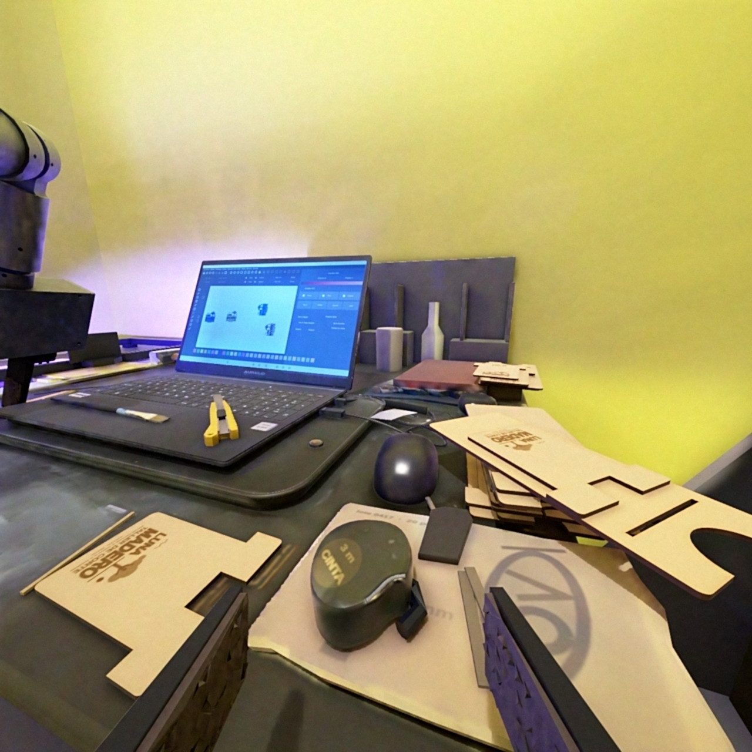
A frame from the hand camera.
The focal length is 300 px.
How much left-right adjustment before the fingers are lined up with pixel (47, 585)? Round it.
left 7 inches
How much left-right adjustment before the fingers are lined up with pixel (510, 745)? Round it.
right 2 inches
How much left-right adjustment before the fingers are lined up with the black laptop tray at (288, 466)? Round it.
left 3 inches
How much left-right adjustment before the fingers are lined up with pixel (92, 411)? Round it.
left 13 inches
